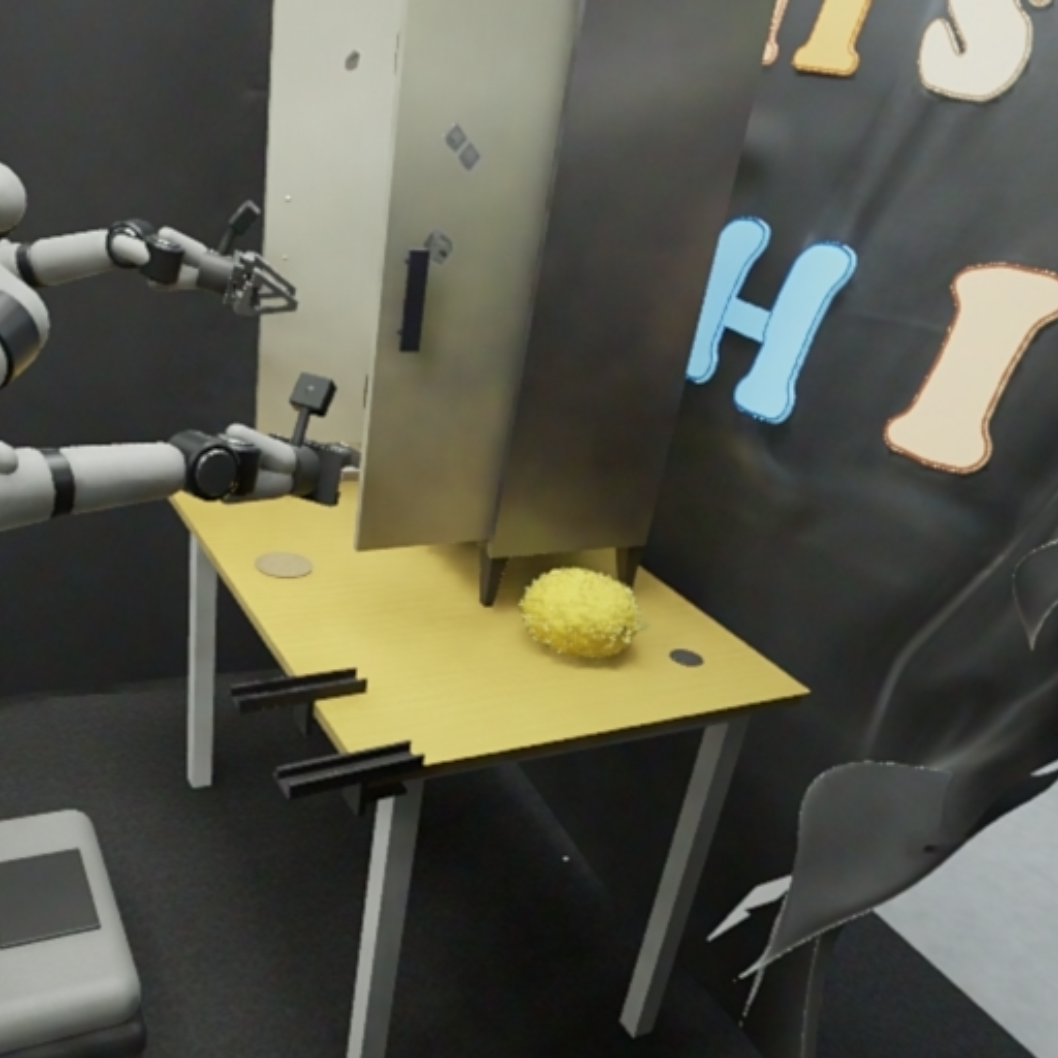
From this photo, how wide is the fuzzy yellow ball seen at (563, 620)? Use a full sentence.
The real-world width of the fuzzy yellow ball seen at (563, 620) is close to 0.12 m.
What would the fuzzy yellow ball seen at (563, 620) measure tip to tip? Use a full sentence.
The length of the fuzzy yellow ball seen at (563, 620) is about 0.18 m.
